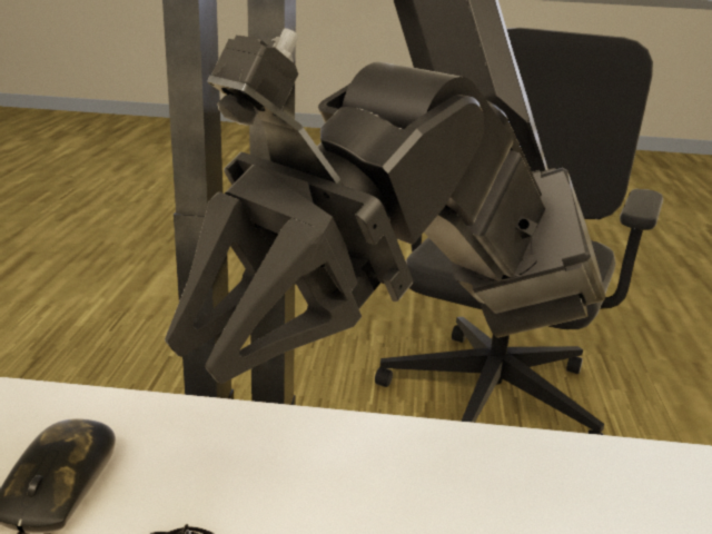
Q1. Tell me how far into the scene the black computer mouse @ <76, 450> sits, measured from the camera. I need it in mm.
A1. 545 millimeters

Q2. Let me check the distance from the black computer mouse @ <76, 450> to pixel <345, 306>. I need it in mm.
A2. 304 millimeters

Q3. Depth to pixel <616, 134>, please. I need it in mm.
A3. 1965 millimeters

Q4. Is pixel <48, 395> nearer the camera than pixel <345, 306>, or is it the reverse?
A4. Pixel <345, 306>

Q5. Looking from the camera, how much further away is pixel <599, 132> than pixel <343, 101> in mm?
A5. 1579 millimeters

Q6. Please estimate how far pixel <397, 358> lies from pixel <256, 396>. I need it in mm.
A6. 1150 millimeters

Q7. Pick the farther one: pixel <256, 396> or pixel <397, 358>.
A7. Pixel <397, 358>

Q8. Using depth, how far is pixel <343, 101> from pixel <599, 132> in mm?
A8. 1739 millimeters

